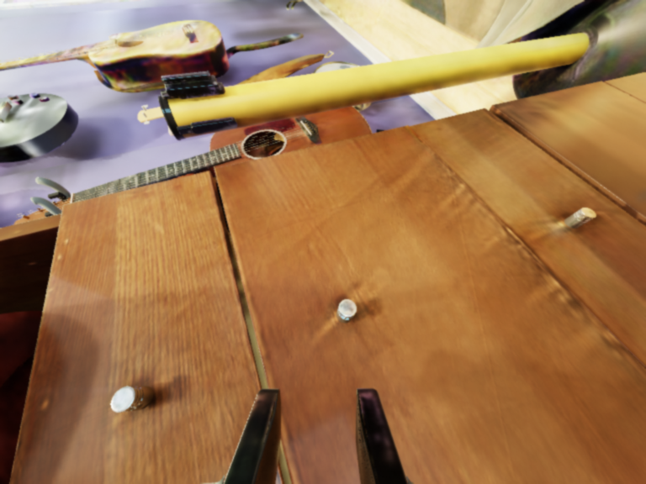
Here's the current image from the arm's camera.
pixel (80, 244) ahead of fingertips along the gripper's pointing direction:
10.7 cm
fingertip approach offset of pixel (204, 179):
15.4 cm
pixel (598, 375) lateral side relative to the gripper:
Right
